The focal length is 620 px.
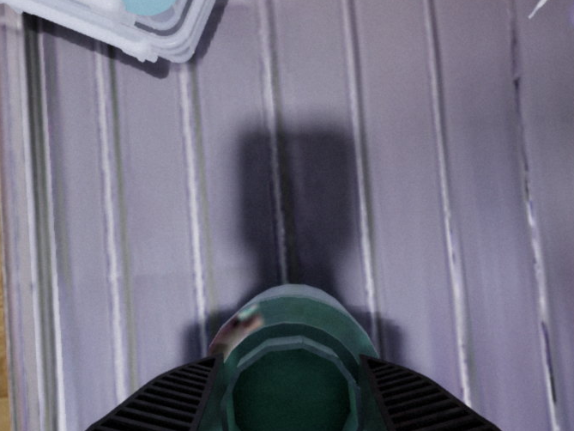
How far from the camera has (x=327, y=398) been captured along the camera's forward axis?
163 mm

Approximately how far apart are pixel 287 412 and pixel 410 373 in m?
0.04

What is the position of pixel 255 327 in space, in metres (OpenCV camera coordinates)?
(-0.009, 0.030, 0.167)

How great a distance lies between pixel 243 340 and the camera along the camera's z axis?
0.16 m

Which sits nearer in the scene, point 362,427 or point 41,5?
point 362,427

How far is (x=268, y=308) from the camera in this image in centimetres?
17.3

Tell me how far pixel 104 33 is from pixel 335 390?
0.15 metres

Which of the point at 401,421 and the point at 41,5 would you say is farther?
the point at 41,5

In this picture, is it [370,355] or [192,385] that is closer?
[192,385]

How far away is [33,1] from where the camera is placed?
21.9 centimetres

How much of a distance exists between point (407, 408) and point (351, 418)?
2.7cm

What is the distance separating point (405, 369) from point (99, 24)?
6.21 inches

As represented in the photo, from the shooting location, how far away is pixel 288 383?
0.16 metres

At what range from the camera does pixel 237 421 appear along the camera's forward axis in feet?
0.53

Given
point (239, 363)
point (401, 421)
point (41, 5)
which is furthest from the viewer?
point (41, 5)

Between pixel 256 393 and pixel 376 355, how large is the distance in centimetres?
3.6

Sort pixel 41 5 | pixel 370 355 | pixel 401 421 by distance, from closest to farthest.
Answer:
pixel 401 421, pixel 370 355, pixel 41 5

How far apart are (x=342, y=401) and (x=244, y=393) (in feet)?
0.09

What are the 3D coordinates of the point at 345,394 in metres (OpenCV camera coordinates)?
(0.015, 0.047, 0.163)

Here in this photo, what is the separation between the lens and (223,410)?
0.477 feet

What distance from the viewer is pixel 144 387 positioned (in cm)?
14.0

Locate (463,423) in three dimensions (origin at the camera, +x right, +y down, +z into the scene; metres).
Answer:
(0.036, 0.043, 0.127)

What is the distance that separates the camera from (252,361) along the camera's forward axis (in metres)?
0.15
